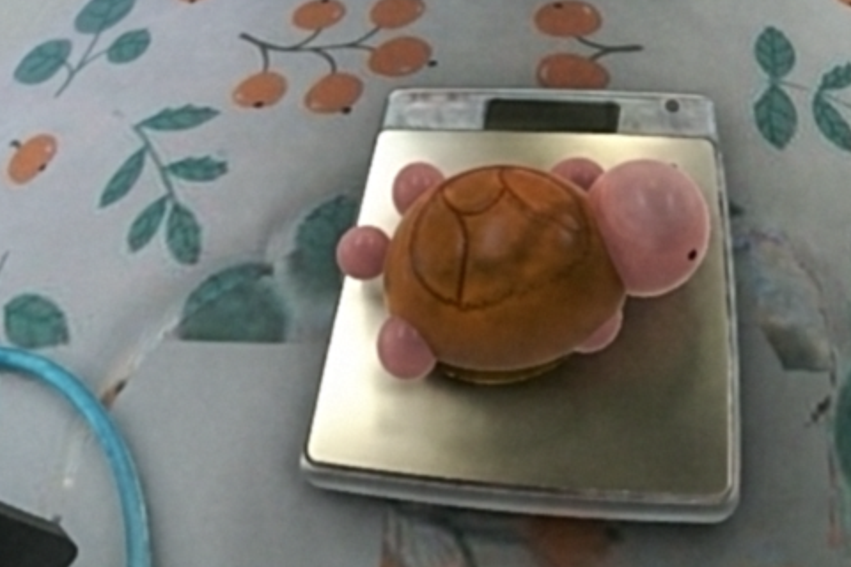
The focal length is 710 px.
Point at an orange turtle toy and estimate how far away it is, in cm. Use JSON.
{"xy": [529, 247], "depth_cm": 14.2}
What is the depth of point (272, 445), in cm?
17.7
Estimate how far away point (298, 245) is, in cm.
21.0
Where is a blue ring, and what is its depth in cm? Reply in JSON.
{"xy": [130, 488], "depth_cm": 17.1}
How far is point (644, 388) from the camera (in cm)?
15.1
